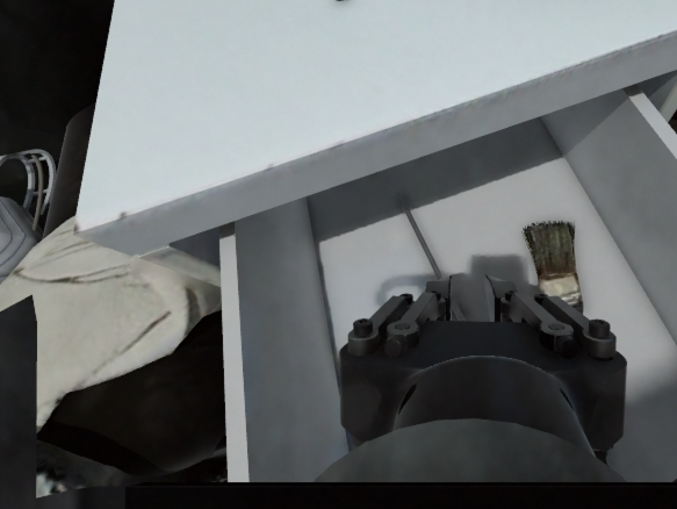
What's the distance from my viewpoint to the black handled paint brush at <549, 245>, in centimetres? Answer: 28.9 centimetres
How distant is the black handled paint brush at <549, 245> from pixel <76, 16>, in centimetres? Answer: 64.8 centimetres
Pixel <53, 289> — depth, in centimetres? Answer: 47.7 centimetres
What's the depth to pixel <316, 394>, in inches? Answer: 11.8 inches
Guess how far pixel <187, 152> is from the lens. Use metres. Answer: 0.210 metres
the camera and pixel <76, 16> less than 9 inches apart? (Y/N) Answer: N
